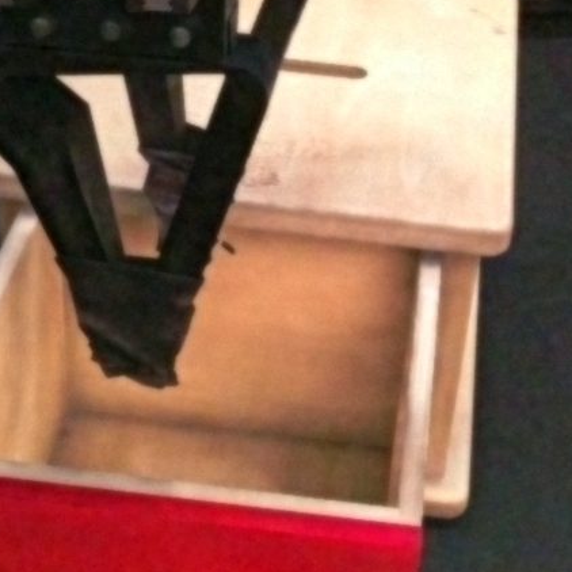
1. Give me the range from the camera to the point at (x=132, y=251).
Maybe 40.6 centimetres.
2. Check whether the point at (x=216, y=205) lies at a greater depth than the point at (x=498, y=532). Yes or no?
No
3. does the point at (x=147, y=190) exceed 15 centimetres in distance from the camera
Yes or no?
Yes
